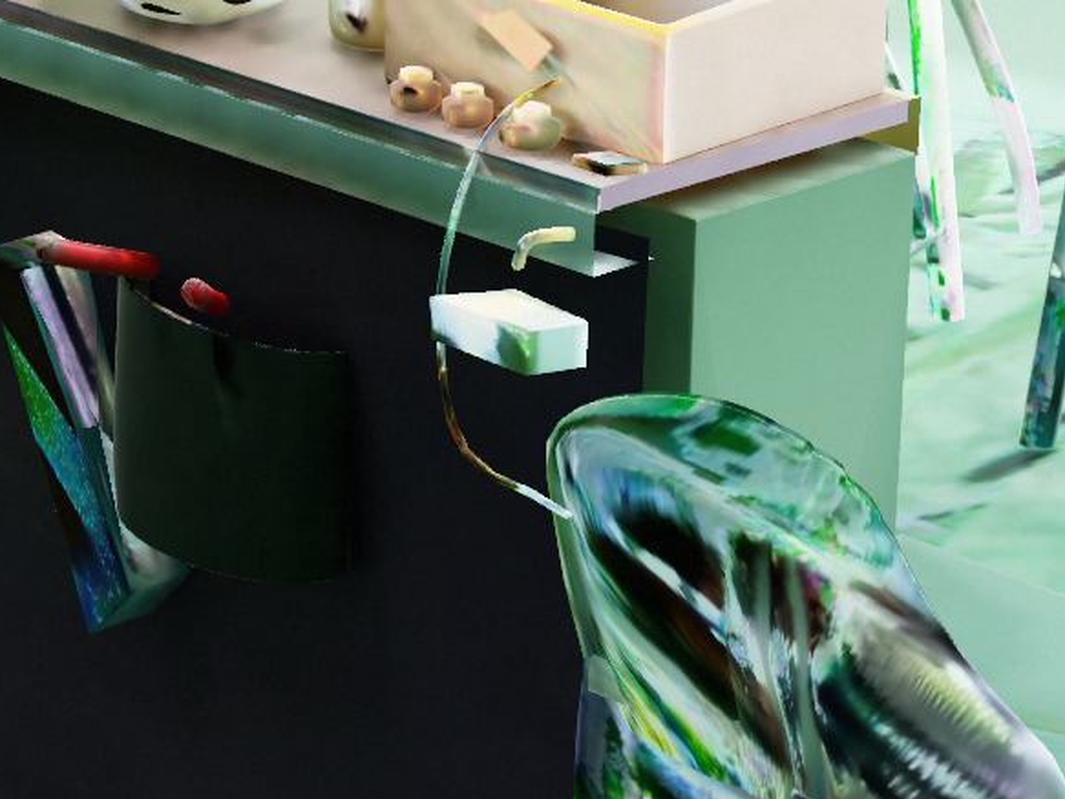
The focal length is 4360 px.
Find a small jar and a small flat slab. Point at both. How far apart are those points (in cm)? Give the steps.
Small jar: pixel (424, 95), depth ≈ 271.5 cm
Small flat slab: pixel (601, 161), depth ≈ 261.2 cm
Gap in the image plane ≈ 11.9 cm
Depth gap = 271.5 - 261.2 = 10.3 cm
Total distance = √(gap in the image plane² + depth gap²) = √(11.9² + 10.3²) = 15.7 cm
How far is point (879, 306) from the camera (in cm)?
280.9
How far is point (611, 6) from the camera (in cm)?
266.2
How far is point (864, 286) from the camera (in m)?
2.79
